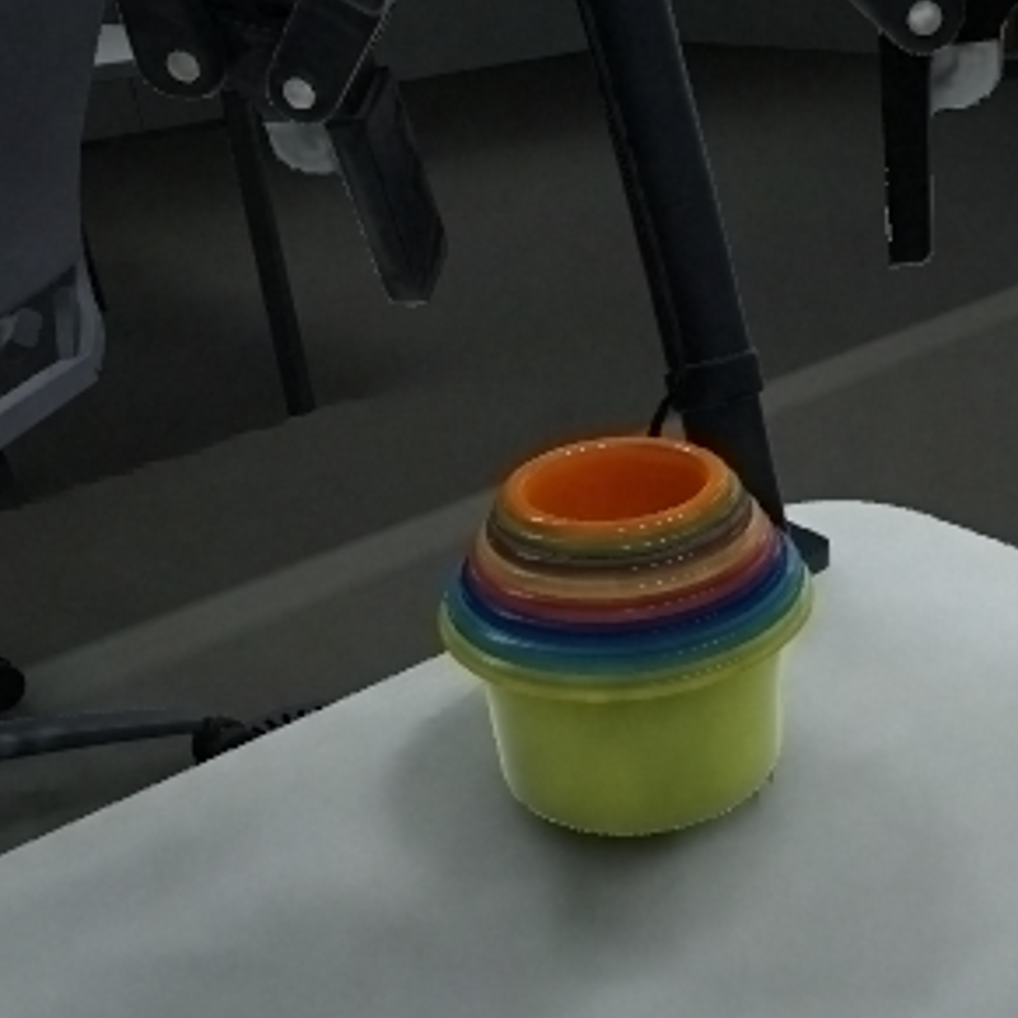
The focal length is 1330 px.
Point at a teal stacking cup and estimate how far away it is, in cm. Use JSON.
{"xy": [739, 627], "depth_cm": 27.7}
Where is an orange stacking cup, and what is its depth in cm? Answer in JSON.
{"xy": [603, 481], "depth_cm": 31.4}
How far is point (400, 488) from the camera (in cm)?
201.9
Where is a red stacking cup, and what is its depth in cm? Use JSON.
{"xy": [488, 585], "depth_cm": 28.4}
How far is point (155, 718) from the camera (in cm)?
130.8
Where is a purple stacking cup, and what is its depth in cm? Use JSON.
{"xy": [743, 515], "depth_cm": 28.8}
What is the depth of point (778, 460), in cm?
202.2
